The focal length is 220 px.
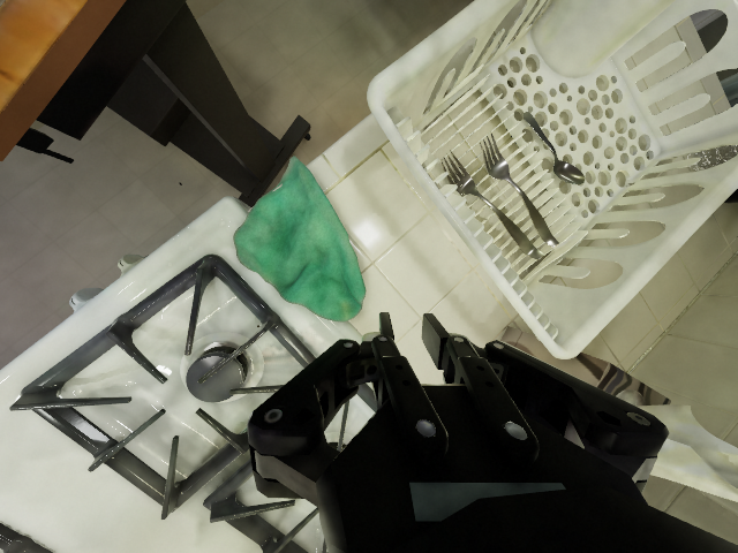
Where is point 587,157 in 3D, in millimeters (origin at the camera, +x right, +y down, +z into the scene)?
(359, -196, 359)

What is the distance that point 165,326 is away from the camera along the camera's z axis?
278 millimetres

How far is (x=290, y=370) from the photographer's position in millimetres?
333

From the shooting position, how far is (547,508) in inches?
1.21

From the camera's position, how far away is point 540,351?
0.290 metres

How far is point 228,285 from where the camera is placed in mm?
279

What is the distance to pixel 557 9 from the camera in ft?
0.926

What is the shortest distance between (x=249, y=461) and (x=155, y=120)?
3.997 feet

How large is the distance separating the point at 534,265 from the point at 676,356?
30.6cm

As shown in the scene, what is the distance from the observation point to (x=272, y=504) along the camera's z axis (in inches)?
11.44

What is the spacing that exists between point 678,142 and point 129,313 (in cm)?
81.6

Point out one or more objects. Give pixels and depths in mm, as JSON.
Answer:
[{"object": "white dish rack", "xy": [595, 45], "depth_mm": 285}, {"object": "spoon", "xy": [560, 167], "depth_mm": 331}, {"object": "fork", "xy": [542, 230], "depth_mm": 315}, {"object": "stove grate", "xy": [77, 361], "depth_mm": 251}, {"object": "green towel", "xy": [306, 270], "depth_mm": 272}]

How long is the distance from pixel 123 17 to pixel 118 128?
1112 millimetres

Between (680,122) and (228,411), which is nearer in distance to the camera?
(228,411)

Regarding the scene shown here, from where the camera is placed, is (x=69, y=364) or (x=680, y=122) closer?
(x=69, y=364)

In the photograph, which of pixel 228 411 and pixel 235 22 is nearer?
pixel 228 411

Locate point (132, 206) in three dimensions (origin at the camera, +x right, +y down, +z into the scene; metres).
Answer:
(-1.112, -0.328, 1.027)

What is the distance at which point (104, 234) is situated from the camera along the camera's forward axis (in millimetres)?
1014
